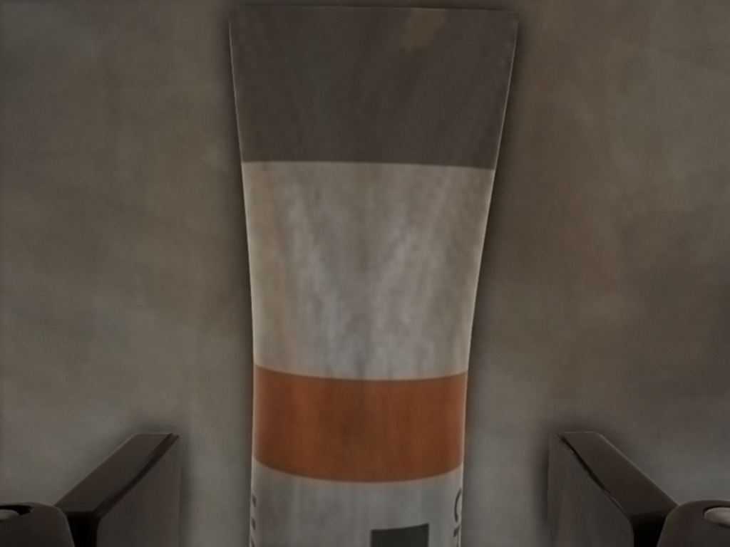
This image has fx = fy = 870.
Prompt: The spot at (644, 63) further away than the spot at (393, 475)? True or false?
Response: true

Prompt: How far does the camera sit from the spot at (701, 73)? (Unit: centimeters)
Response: ~13.2 centimeters

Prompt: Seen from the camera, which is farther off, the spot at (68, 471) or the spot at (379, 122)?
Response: the spot at (68, 471)

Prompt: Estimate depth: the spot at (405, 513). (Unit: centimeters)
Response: ~11.1 centimeters

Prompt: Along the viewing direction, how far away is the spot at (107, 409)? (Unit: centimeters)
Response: ~14.2 centimeters

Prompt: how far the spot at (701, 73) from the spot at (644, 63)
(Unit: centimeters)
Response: ~0.9 centimeters

